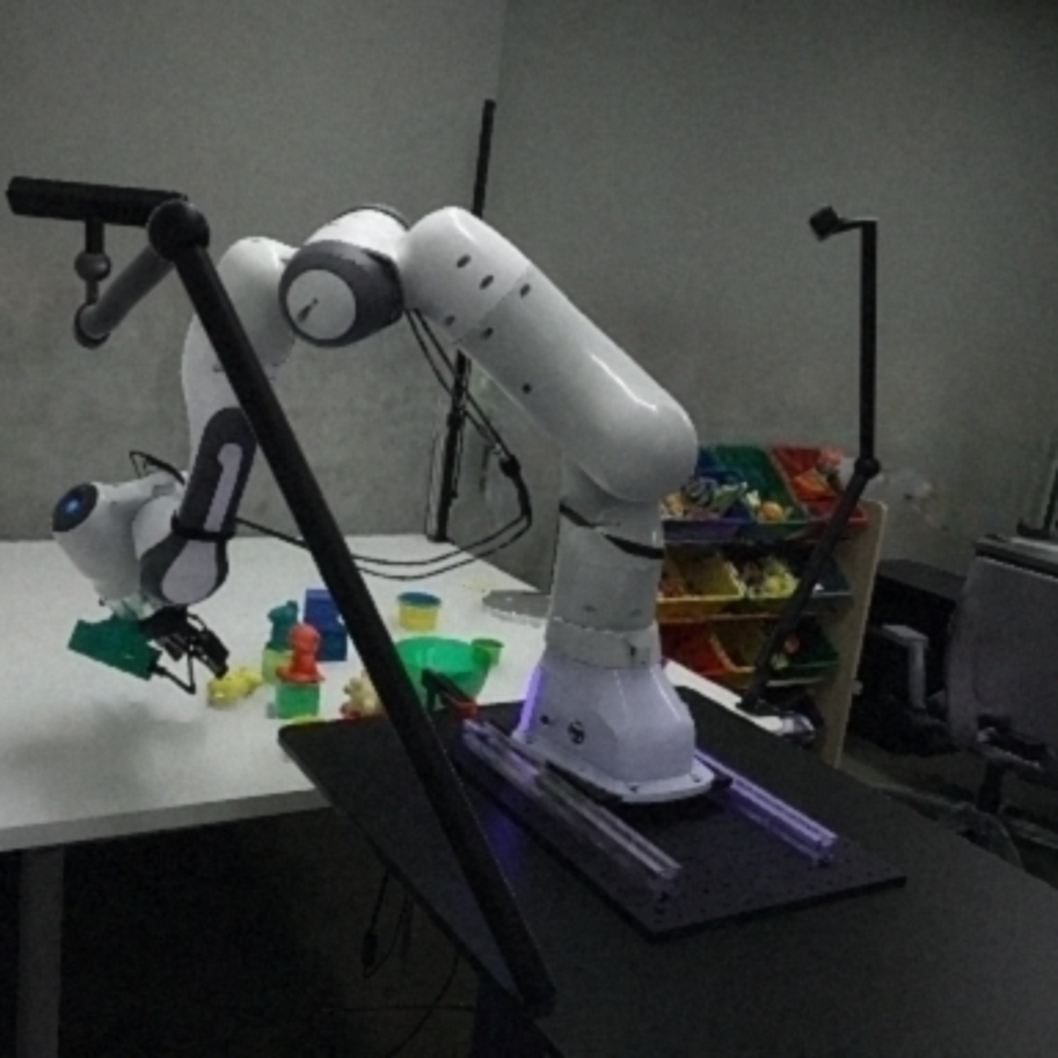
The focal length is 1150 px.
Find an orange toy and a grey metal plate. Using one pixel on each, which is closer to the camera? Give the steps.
Orange toy: pixel (301, 637), depth ≈ 157.7 cm
Grey metal plate: pixel (533, 604), depth ≈ 221.7 cm
Comparison: 157.7 < 221.7
Closer to the camera: orange toy
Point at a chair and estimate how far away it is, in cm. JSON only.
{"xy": [1004, 635], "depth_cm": 242.8}
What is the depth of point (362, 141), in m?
2.490
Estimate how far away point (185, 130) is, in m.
2.321
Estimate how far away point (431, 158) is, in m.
2.570
